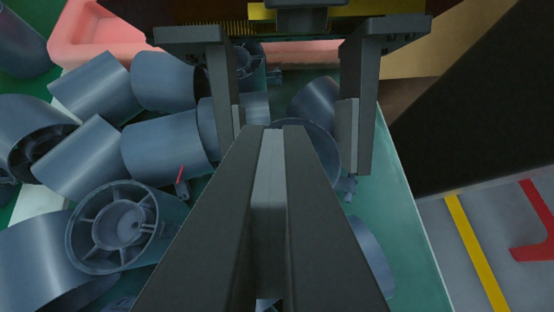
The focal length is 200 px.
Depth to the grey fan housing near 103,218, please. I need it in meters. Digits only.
0.128
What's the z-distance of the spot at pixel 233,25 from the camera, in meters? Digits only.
0.093
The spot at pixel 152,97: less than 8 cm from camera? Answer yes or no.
No
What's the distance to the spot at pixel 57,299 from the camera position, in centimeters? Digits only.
14.1
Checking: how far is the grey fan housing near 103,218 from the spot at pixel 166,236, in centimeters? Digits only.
4.0
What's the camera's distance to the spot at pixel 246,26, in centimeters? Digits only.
9.3
